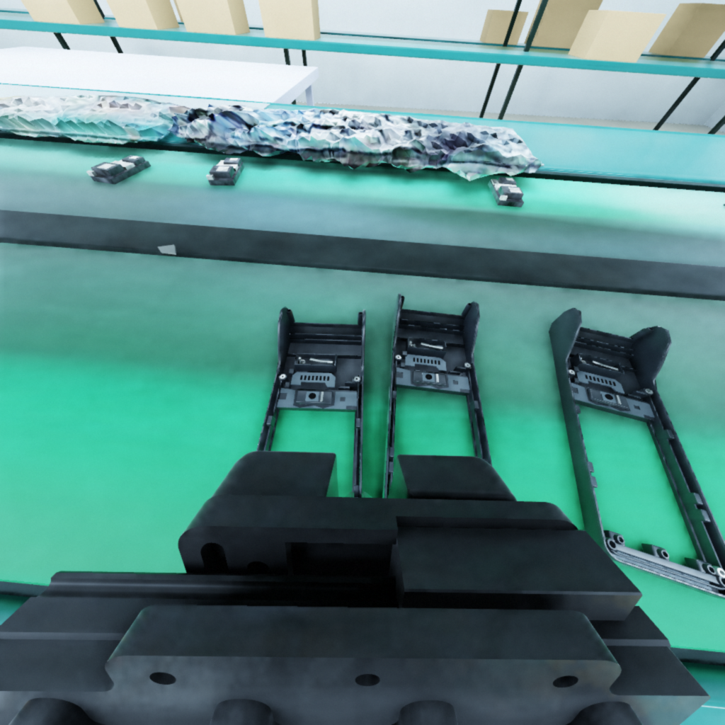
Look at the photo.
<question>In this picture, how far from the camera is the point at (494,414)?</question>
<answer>182 millimetres</answer>
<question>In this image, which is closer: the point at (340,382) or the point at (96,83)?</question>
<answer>the point at (340,382)</answer>
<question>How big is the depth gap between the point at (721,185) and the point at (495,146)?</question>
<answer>73 millimetres</answer>
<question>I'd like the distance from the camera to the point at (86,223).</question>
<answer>296 millimetres</answer>
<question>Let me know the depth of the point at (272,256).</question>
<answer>272 millimetres</answer>
